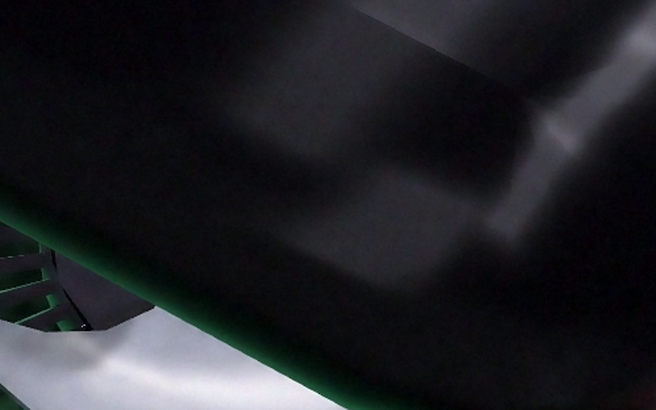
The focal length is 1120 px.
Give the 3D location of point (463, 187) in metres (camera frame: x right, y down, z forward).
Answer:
(0.009, -0.001, 0.071)

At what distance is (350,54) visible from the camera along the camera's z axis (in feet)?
0.234

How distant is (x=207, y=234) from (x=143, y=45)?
0.013 meters

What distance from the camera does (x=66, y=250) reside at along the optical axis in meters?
0.075

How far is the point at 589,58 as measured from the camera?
7.2 centimetres

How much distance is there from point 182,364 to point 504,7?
0.114m

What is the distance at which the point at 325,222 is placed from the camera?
0.071 metres

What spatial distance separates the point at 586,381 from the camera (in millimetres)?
72

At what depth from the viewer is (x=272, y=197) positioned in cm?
7.1

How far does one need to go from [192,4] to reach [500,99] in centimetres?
2.1

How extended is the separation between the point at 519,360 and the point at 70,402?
0.368ft

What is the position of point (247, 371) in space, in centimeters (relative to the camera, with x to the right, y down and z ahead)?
(-1.2, 2.6, 17.2)

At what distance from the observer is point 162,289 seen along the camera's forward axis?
0.244 feet

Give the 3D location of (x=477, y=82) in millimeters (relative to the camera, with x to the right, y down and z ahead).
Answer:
(10, -8, 71)

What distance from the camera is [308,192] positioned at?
71 millimetres

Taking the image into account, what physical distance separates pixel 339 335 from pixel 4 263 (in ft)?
0.450

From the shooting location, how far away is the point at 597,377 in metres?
0.072
